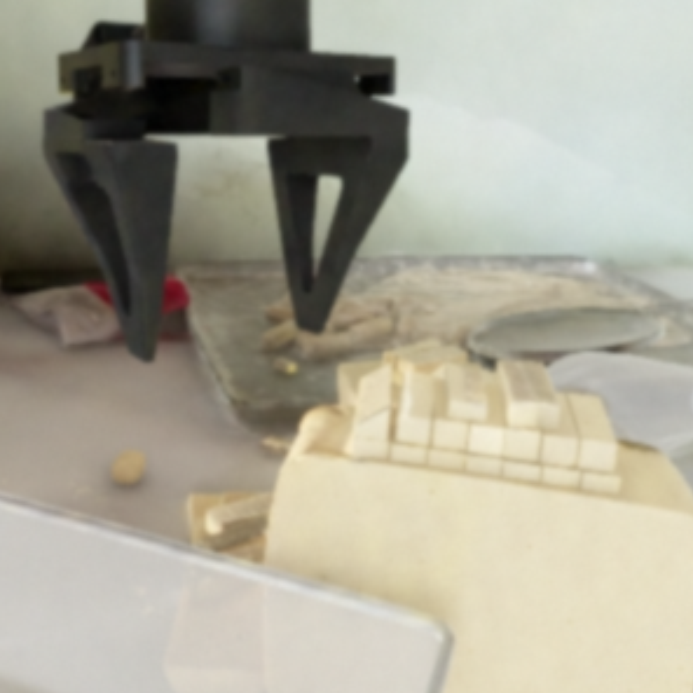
Going by depth from the camera, is the round metal sieve at pixel [567, 326] the nearer one relative to pixel [497, 537]?
1) Yes
2) No
2
camera to the cheese stick at pixel [457, 375] distance pls
1) 40.4 cm
2) 76.5 cm
1
What is the distance between pixel [340, 202] and the round metal sieve at pixel [567, 326], measured point to point?
1) 32.4 cm
2) 70.5 cm
3) 14.9 cm
2
Measure the cheese stick at pixel [457, 375] to pixel [450, 450], straight line.
1) 2.1 cm
2) 4.0 cm
2
i need the depth for pixel [244, 373]
1) 216.5 cm
2) 80.0 cm
3) 131.6 cm
2
Pixel [340, 202] — depth?
1) 29.4 cm
2) 13.6 cm
3) 6.3 cm
1
Where along the depth axis is pixel [293, 497], counting from the camera?
1) 18.1 cm
2) 3.8 cm
3) 8.3 cm
4) 39.5 cm
4
